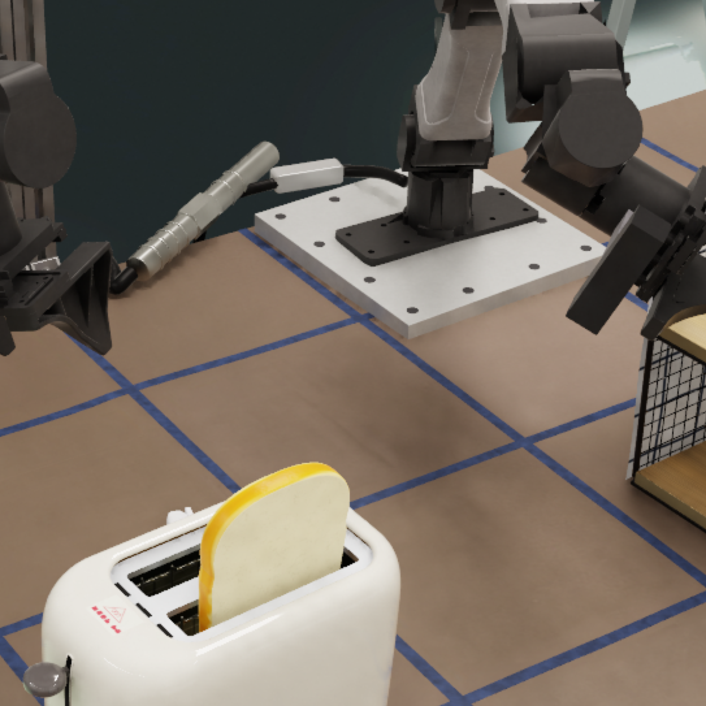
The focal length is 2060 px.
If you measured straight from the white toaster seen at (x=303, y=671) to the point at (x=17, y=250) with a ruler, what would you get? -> My estimate is 0.31 m.
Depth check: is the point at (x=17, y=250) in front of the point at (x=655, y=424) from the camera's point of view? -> Yes
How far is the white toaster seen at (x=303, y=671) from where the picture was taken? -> 1.26 m or so.
